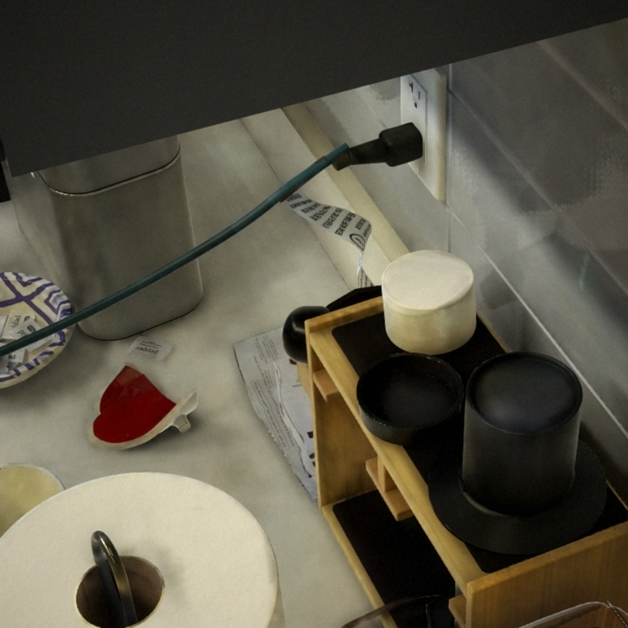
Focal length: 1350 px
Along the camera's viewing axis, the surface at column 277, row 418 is 44.8 in out.
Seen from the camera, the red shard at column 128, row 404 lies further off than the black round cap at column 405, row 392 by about 10.6 in.
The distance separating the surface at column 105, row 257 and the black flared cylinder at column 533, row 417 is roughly 20.6 in.
